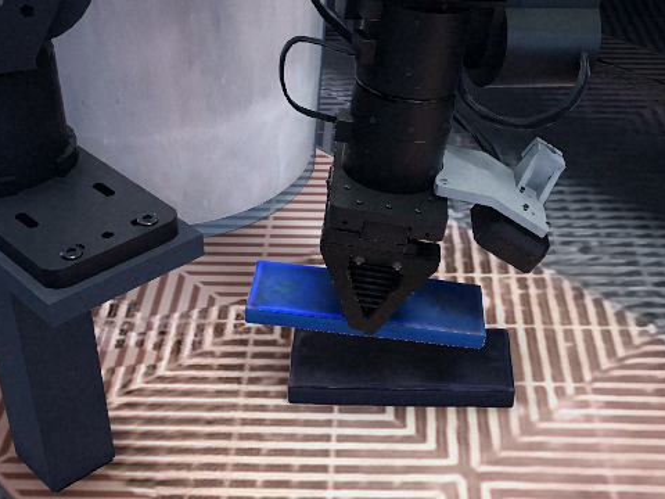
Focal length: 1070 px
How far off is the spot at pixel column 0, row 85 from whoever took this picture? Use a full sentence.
The camera is separated from the spot at pixel column 0, row 85 by 18.9 in.
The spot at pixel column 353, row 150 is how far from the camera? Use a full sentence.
Looking through the camera, the spot at pixel column 353, row 150 is about 23.3 in away.
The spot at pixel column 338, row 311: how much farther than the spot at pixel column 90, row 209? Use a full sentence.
Compared with the spot at pixel column 90, row 209, the spot at pixel column 338, row 311 is farther from the lens by 5.9 in.
